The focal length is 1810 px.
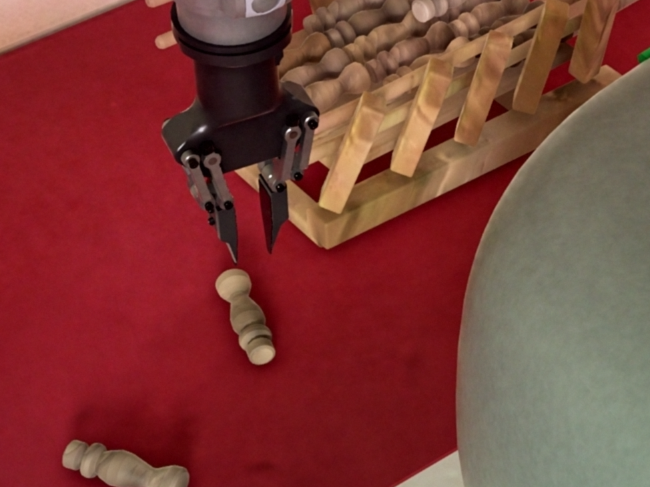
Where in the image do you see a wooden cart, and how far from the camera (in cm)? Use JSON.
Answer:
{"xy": [425, 178], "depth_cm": 126.8}

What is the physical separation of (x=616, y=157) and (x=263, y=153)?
0.834ft

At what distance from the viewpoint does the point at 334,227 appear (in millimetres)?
1241

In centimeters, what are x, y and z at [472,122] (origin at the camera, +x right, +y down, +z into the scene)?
(10.2, -8.4, 126.0)

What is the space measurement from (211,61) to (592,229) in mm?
250

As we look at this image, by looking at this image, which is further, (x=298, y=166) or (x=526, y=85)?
(x=526, y=85)

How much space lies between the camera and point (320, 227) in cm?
124.2

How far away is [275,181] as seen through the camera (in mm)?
1116

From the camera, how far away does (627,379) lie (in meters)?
0.819

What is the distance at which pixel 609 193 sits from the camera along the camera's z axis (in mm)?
901

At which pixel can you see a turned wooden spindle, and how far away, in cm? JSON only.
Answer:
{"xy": [252, 315], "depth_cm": 118.1}

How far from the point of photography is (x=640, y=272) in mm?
856

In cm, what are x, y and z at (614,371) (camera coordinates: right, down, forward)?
(13.2, 5.8, 82.4)

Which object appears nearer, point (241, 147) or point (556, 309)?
point (556, 309)

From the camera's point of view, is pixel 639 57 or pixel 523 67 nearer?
pixel 639 57

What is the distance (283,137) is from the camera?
1092 mm

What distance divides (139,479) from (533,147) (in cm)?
40.9

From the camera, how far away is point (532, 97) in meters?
1.288
